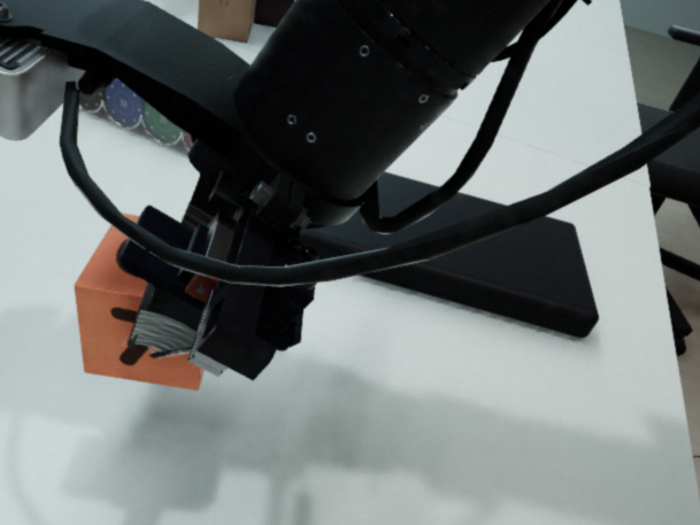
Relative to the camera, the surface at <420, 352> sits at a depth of 354 mm.
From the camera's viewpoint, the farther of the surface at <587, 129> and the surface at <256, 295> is the surface at <587, 129>.
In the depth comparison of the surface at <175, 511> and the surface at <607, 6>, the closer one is the surface at <175, 511>.
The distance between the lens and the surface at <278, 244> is 182 mm.
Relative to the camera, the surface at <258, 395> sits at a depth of 302 mm.
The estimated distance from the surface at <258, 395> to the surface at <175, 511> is 73 mm.
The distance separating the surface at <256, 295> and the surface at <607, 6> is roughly 1556 mm.
